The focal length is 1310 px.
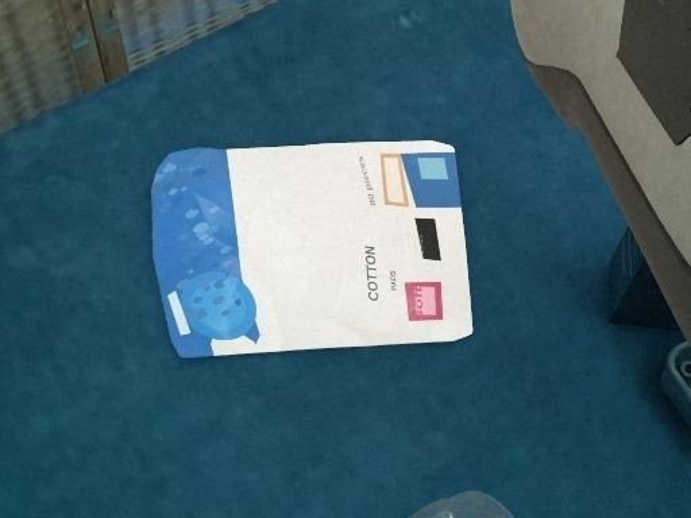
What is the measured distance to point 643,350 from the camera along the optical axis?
74.1 centimetres

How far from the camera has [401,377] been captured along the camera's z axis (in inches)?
28.71

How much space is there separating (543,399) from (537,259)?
86 millimetres

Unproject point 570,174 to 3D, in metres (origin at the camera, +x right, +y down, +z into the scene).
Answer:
(0.135, -0.051, 0.787)

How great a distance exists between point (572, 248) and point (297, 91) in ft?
0.635

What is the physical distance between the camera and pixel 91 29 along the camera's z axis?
116.6 cm

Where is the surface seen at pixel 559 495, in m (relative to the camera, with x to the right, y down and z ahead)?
(0.115, 0.127, 0.704)

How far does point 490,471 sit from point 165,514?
0.176 m

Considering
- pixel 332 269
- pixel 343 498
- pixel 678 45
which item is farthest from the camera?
pixel 332 269

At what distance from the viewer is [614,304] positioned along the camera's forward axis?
0.733 metres

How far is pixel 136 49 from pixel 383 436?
0.638 m

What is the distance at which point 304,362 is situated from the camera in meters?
0.731

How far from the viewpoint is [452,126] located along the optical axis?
79.9 centimetres

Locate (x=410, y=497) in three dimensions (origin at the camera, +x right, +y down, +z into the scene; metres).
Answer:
(0.035, 0.128, 0.701)

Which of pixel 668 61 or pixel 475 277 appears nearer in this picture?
pixel 668 61

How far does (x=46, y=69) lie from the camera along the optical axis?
1.182m

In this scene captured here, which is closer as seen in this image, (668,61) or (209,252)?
(668,61)

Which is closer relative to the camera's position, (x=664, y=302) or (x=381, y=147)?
(x=664, y=302)

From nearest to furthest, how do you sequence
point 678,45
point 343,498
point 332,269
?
point 678,45 < point 343,498 < point 332,269

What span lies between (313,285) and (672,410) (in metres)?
0.212

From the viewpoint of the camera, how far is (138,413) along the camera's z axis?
2.345 ft

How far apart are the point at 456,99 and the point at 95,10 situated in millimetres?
462

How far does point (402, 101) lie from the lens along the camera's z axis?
0.805 meters
